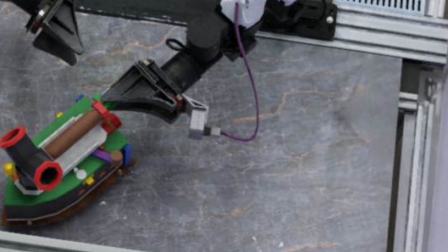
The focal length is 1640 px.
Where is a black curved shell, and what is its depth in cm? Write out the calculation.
Pixel: (11, 213)
Opposite edges: (6, 220), (106, 177)
Size in pixels = √((106 − 6)² + (220 − 177)²) = 109 px
Real size ≈ 18.5 cm
Distance from the camera = focal length × real size / size in pixels = 1640 × 18.5 / 109 = 278.3 cm
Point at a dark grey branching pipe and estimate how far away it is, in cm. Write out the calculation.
Pixel: (43, 170)
Opposite edges: (4, 135), (54, 187)
Size in pixels = √((54 − 4)² + (187 − 135)²) = 72 px
Real size ≈ 11.9 cm
Distance from the camera = focal length × real size / size in pixels = 1640 × 11.9 / 72 = 271.1 cm
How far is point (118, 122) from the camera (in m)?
2.805
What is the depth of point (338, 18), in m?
3.010
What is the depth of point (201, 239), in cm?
283.0
